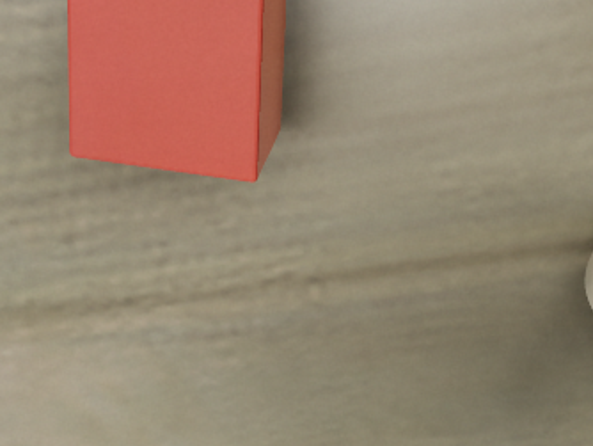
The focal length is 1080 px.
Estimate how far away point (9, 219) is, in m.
0.20
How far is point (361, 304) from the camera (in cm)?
21.0
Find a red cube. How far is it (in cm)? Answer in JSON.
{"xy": [180, 59], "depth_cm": 16.0}
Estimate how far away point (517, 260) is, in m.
0.21
